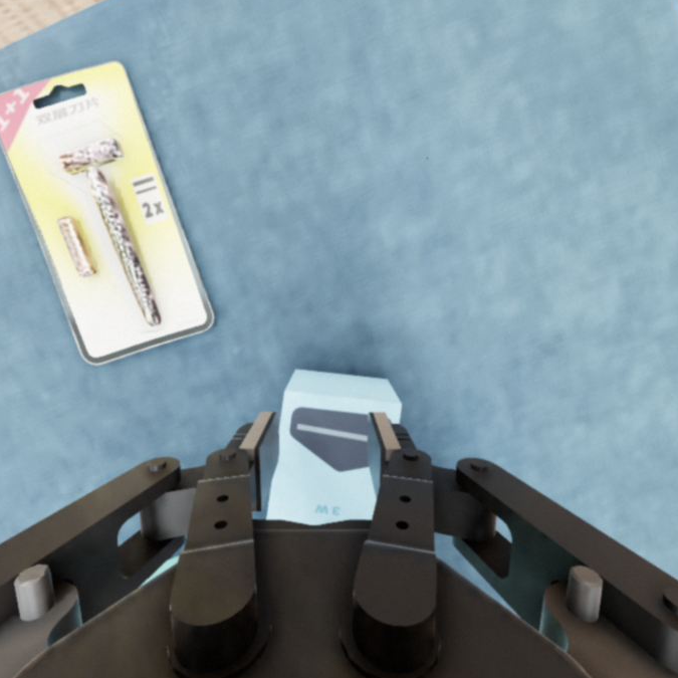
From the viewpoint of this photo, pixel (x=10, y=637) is 60 mm away.
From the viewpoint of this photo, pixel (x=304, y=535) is 76 mm away.
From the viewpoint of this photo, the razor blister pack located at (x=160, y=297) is 266 mm away.
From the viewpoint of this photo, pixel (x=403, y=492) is 82 mm away.
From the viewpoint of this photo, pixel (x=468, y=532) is 101 mm away.
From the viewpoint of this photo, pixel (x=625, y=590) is 63 mm away.
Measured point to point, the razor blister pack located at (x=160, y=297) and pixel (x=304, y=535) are 237 mm apart.
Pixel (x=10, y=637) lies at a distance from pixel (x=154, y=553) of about 36 mm.
